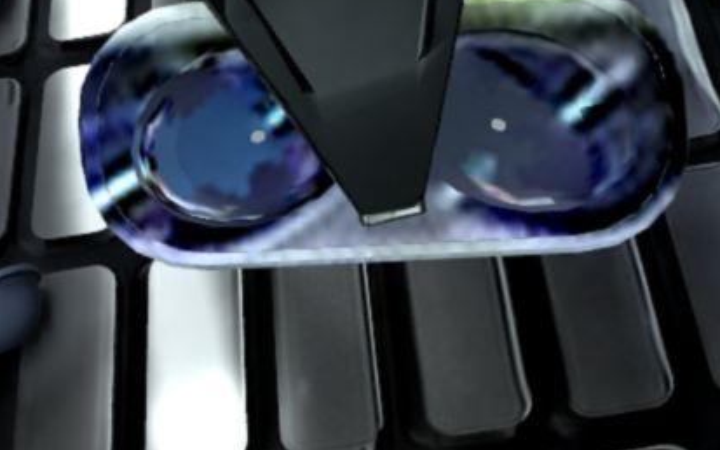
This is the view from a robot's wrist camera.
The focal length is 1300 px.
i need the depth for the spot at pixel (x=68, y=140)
13.9 inches

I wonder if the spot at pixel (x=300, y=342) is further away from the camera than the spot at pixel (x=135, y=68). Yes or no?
yes

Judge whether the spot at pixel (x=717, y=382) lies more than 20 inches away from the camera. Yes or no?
no

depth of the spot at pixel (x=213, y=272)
12.6 inches

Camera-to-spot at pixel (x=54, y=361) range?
12.3 inches

